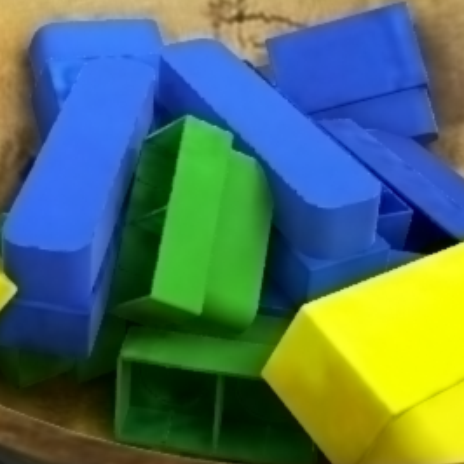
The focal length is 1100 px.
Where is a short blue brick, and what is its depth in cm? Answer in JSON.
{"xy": [381, 82], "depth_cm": 47.2}
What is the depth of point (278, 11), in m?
0.526
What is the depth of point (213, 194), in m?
0.357
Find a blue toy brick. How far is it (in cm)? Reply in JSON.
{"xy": [60, 197], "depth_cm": 34.8}
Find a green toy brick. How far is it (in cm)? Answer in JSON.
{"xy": [173, 217], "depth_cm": 34.7}
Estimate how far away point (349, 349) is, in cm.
29.8
